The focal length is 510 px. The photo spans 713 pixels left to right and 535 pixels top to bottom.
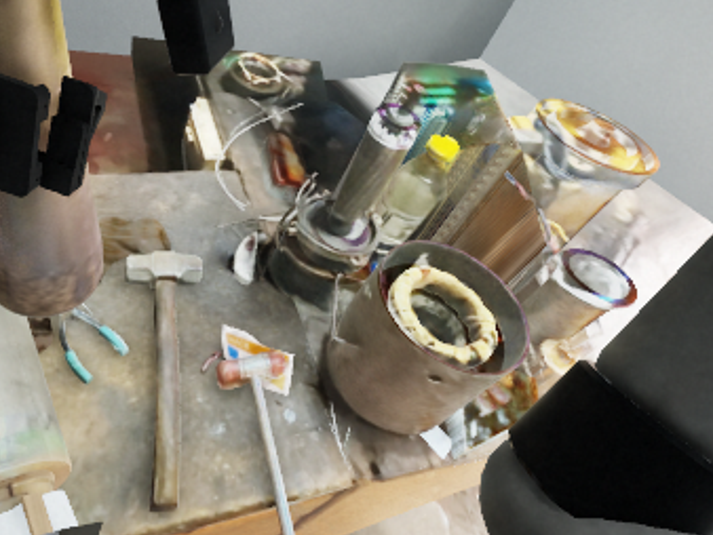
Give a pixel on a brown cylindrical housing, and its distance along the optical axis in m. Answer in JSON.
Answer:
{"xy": [467, 342], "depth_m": 0.693}

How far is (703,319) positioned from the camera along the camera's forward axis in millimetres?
283

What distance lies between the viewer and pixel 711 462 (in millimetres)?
282

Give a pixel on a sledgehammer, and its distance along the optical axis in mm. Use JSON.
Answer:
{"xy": [148, 272], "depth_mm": 650}

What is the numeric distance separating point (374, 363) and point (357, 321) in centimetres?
5.4

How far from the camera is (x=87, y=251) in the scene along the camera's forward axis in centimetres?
39.5

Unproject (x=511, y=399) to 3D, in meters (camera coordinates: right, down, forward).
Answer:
(0.188, 0.168, 0.773)

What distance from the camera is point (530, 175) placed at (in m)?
0.748

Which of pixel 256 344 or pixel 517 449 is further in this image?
pixel 256 344

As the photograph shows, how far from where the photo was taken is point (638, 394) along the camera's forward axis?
0.292 meters

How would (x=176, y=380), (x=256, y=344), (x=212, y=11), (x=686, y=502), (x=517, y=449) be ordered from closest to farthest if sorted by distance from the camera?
1. (x=212, y=11)
2. (x=686, y=502)
3. (x=517, y=449)
4. (x=176, y=380)
5. (x=256, y=344)

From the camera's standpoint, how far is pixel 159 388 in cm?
57.3

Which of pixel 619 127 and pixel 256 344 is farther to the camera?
pixel 619 127

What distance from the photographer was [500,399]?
763 millimetres

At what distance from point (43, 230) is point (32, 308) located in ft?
0.291

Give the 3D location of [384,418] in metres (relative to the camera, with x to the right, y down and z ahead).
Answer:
(0.023, 0.184, 0.694)

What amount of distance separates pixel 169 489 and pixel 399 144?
45.1 centimetres

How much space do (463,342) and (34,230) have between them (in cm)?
52.1

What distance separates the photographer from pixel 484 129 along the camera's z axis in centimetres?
72.5
